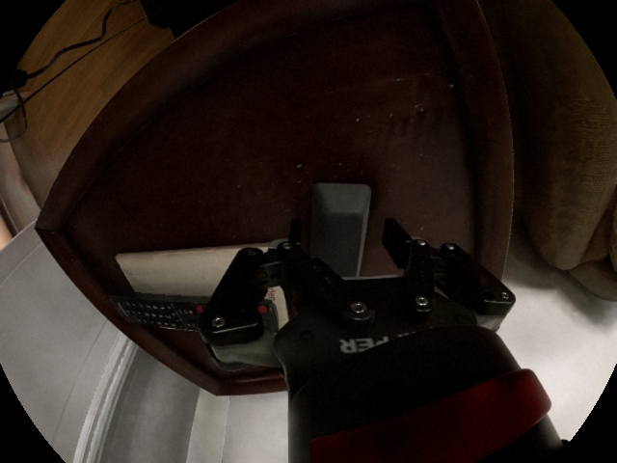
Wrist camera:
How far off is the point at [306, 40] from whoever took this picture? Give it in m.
Looks like 0.117 metres.
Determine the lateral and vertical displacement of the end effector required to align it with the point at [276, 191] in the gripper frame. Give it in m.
The in-plane displacement from the gripper axis to the point at [276, 191] amounts to 0.049 metres left and 0.024 metres up.
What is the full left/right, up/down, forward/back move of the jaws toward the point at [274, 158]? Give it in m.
0.050 metres left, 0.050 metres up and 0.013 metres forward in the gripper frame.
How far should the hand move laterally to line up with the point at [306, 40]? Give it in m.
About 0.027 metres left.
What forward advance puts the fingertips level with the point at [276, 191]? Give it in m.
About 0.015 metres, forward only.
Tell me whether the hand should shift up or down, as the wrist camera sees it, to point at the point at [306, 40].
The gripper should go up.
